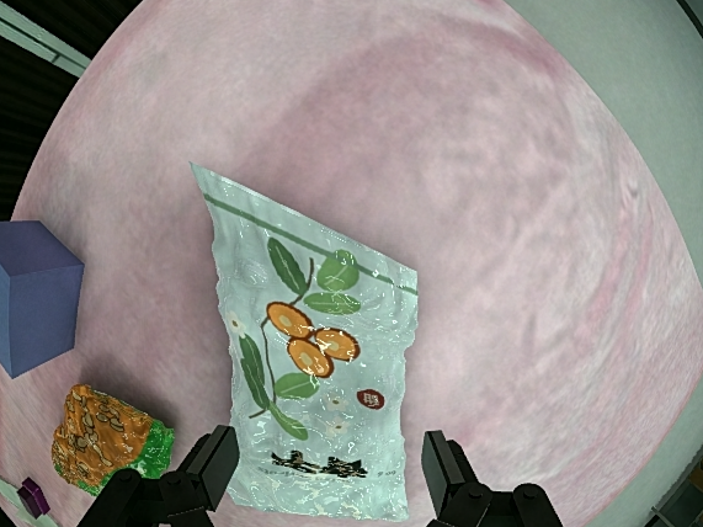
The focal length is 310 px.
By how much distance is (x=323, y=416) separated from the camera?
13.5 cm

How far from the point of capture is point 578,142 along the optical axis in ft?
0.533

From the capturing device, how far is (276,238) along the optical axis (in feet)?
0.454

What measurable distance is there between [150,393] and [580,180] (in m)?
0.336

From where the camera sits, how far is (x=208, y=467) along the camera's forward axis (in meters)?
0.089

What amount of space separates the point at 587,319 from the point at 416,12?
0.243 metres

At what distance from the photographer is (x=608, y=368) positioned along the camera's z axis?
0.182 m

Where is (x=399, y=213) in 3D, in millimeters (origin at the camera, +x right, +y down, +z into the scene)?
(26, -27, 166)

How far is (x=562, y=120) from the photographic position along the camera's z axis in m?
0.161

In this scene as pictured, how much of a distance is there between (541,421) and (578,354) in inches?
2.32

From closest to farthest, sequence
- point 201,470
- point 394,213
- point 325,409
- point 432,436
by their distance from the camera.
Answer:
point 201,470 < point 432,436 < point 325,409 < point 394,213

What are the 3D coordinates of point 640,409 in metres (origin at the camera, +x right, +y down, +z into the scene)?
(0.296, 0.152, 0.191)

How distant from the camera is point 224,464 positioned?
0.337 feet

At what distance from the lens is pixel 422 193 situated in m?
0.165

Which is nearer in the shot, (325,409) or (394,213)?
(325,409)

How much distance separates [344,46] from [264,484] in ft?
0.884

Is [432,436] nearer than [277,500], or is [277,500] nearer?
[432,436]
